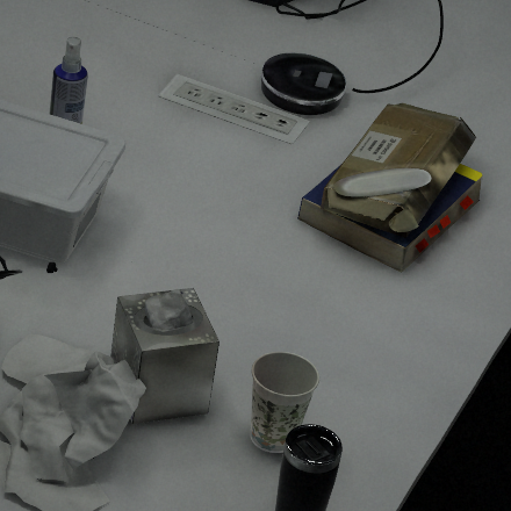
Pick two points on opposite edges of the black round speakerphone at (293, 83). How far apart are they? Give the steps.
True span ≈ 13.8 cm
Edge pixels: (261, 83), (346, 83)
Apparent span = 346 - 261 = 85 px
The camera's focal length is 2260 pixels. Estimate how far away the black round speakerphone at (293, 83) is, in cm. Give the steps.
Distance = focal length × true span / apparent span = 2260 × 13.8 / 85 = 366.9 cm
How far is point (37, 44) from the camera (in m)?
3.630
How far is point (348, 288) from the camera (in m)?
3.264
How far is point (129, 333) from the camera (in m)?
2.945
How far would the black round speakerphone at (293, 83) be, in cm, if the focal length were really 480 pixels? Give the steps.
Distance = focal length × true span / apparent span = 480 × 13.8 / 85 = 77.9 cm
